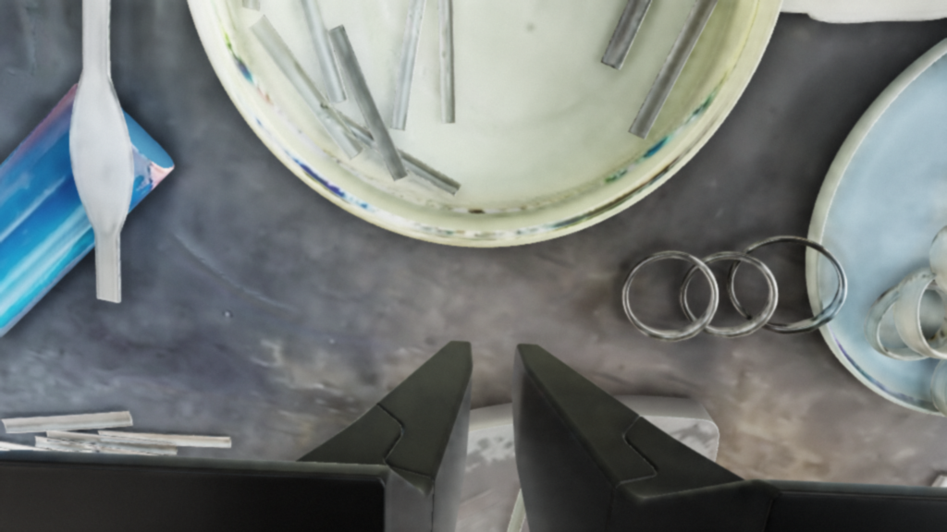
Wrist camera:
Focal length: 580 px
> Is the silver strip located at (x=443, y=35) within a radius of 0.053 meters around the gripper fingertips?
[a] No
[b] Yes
[a]
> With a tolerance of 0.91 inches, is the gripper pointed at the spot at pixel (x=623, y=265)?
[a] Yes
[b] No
[b]
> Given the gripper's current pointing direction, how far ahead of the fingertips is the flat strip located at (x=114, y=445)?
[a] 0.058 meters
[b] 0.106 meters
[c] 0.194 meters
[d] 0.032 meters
[d]
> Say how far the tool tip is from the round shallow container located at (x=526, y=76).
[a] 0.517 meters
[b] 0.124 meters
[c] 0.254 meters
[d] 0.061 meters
[d]
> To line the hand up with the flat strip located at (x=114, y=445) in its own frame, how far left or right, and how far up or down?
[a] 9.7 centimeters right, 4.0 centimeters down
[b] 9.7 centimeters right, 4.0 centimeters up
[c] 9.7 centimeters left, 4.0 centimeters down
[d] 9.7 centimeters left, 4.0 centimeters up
[c]
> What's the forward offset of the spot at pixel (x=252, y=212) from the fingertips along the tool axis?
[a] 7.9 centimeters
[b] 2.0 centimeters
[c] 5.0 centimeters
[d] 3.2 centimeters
[d]
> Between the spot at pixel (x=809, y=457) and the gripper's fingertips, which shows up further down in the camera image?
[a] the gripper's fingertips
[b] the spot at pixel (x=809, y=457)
[b]
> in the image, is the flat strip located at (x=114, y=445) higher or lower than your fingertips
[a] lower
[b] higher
[a]
